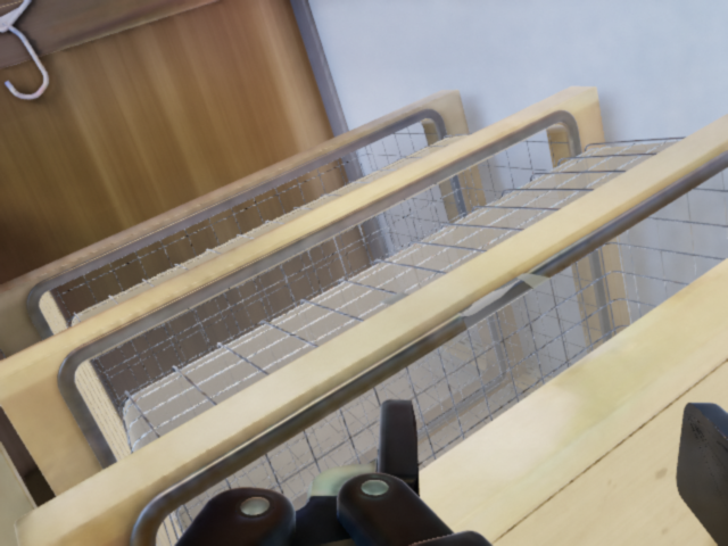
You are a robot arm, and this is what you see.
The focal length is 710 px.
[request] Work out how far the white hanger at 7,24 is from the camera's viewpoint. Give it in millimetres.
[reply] 1016 millimetres
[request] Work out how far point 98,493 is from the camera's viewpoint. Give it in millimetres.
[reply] 322 millimetres
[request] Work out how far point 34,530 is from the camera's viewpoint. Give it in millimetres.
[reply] 311 millimetres
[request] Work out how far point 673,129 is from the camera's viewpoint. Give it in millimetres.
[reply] 714 millimetres
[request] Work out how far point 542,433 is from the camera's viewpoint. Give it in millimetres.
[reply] 268 millimetres
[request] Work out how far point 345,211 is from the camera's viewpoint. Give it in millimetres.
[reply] 596 millimetres
